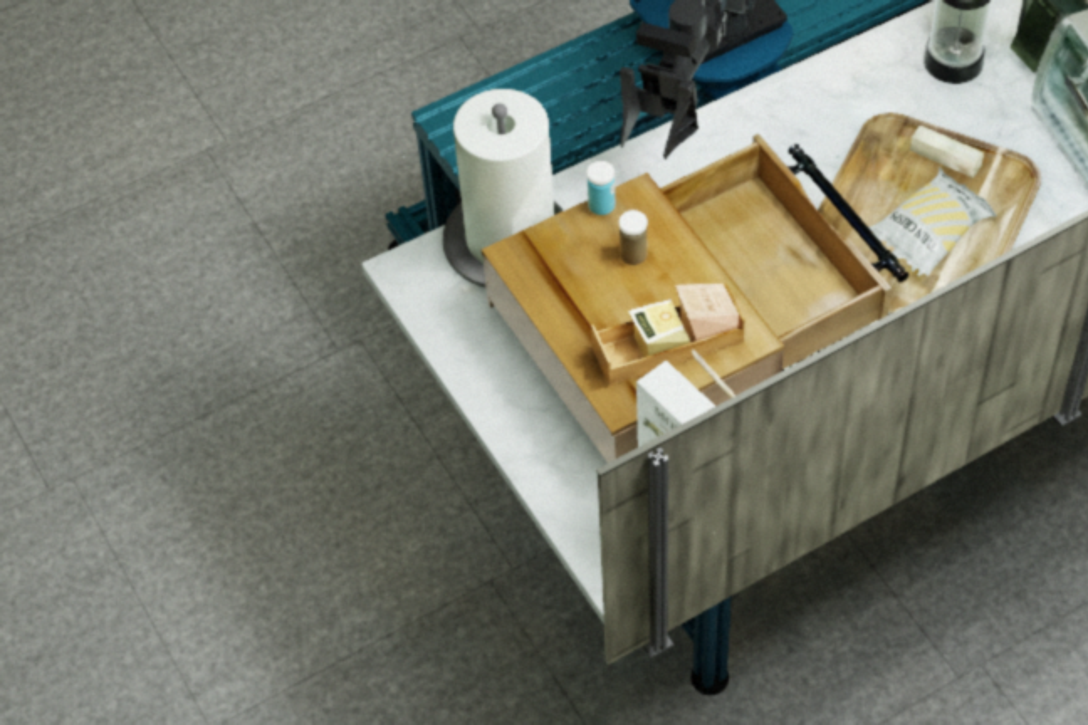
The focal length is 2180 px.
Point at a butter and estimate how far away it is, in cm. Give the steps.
Pixel: (957, 153)
Opposite edges: (911, 136), (980, 166)
Size in the image = sqrt((980 - 911)^2 + (166 - 136)^2) = 75 px
True size ≈ 12.4 cm
Depth = focal length * true size / size in the image = 2180 * 12.4 / 75 = 360.4 cm
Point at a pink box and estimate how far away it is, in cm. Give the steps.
Pixel: (702, 318)
Opposite edges: (704, 283), (713, 335)
Size in the image = sqrt((713 - 704)^2 + (335 - 283)^2) = 53 px
True size ≈ 7.9 cm
Depth = focal length * true size / size in the image = 2180 * 7.9 / 53 = 324.9 cm
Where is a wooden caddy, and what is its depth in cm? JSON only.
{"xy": [608, 348], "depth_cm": 325.4}
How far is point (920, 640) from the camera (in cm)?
391.6
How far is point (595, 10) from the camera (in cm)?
481.8
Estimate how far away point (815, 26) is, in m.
3.950
